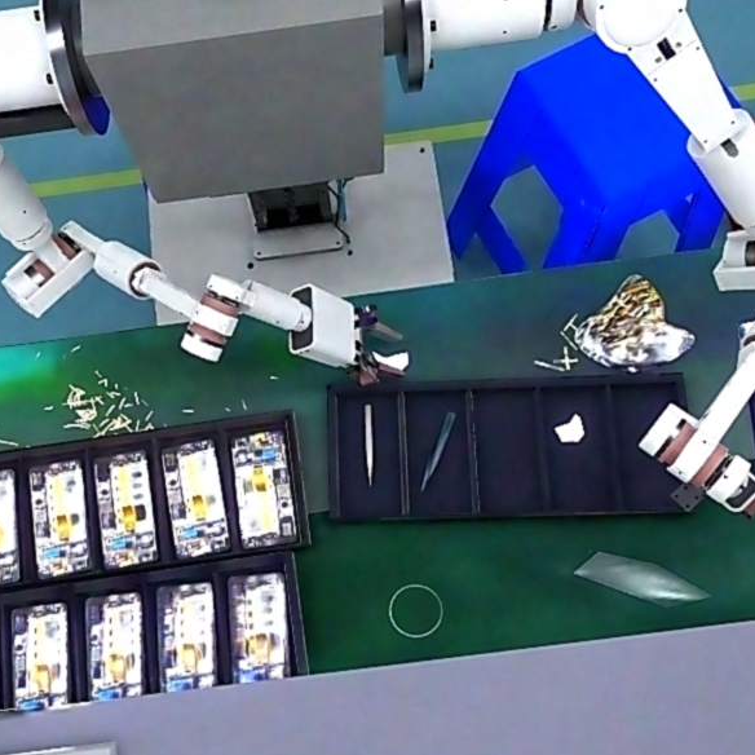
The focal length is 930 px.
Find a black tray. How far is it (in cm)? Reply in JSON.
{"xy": [526, 467], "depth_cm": 126.4}
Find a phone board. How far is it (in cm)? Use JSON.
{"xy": [120, 680], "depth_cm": 118.7}
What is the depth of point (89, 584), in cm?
121.5
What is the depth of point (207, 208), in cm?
177.7
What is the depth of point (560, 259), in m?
1.69
